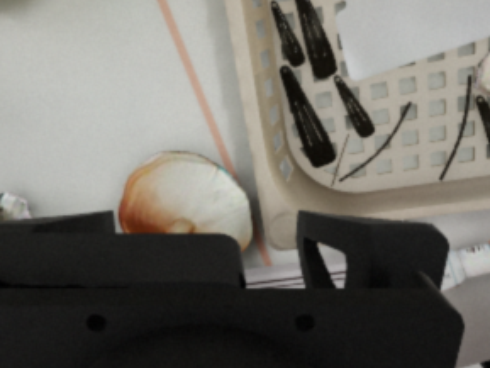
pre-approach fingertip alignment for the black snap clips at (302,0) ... right: 4.7 centimetres / up: 9.0 centimetres
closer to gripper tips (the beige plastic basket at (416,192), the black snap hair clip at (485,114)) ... the beige plastic basket
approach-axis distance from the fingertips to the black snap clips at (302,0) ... 6.4 centimetres
